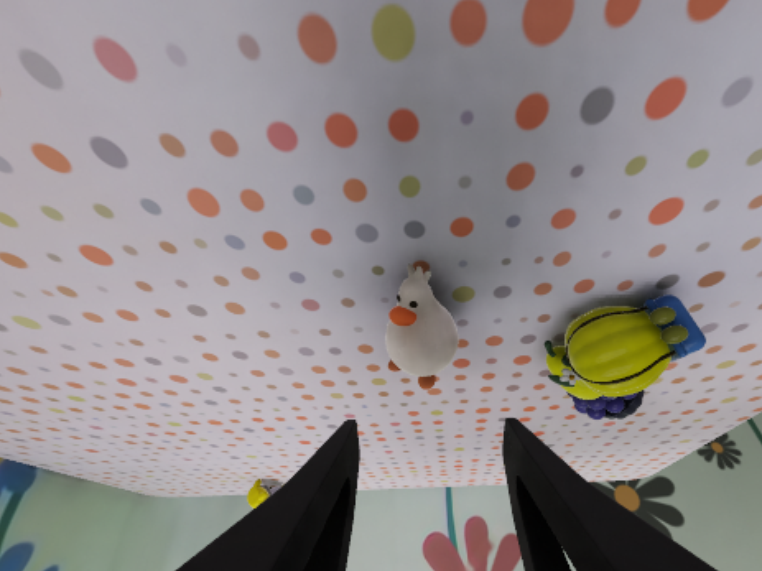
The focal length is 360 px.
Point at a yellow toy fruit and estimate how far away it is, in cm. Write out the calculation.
Position in the image: (629, 341)
Edges: (578, 375), (684, 304)
Size in pixels = √((684 − 578)² + (375 − 304)²) = 128 px
Real size ≈ 4.4 cm
Distance = focal length × real size / size in pixels = 360 × 4.4 / 128 = 12.4 cm
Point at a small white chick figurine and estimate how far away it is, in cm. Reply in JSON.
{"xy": [435, 341], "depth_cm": 12.4}
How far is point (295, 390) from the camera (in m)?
0.209
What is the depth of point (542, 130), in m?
0.088
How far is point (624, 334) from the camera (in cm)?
12.8
